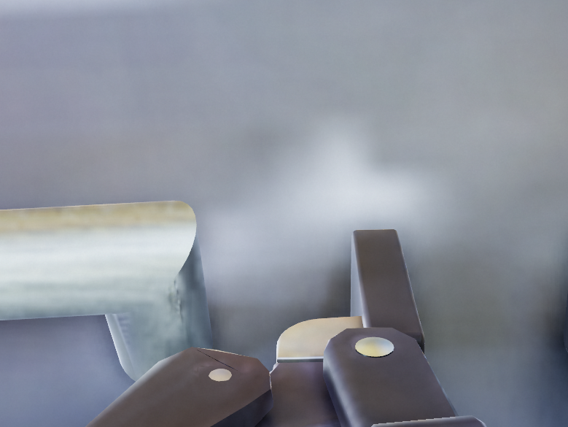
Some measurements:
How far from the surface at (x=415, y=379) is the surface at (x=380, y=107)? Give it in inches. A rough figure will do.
Close to 4 inches.

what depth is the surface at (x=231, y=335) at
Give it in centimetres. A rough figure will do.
It's 17 centimetres away.

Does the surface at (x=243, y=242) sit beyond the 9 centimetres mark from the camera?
yes

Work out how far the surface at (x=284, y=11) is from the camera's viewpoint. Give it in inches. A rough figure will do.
Roughly 8 inches from the viewpoint.

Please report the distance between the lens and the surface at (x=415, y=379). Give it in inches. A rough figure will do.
Looks like 5 inches.

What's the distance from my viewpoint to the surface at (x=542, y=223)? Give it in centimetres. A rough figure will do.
Around 18 centimetres.

